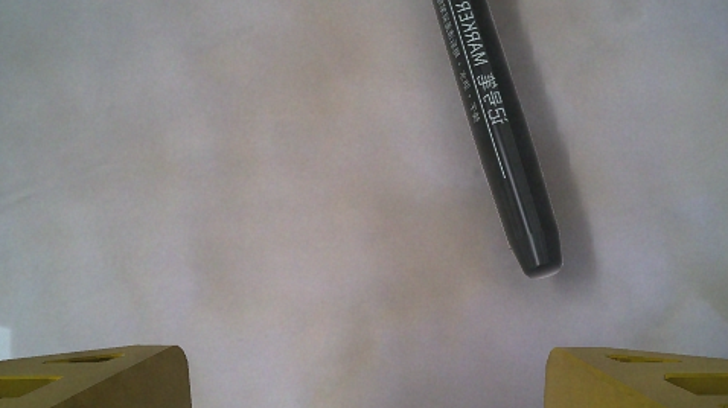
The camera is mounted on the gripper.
nearer jaws the point at (252, 22) vs the black pen: The black pen.
jaw tips to the point at (235, 73) forward along the gripper's pointing direction: 10.8 centimetres.
the point at (58, 314) from gripper fingertips: 9.8 centimetres.
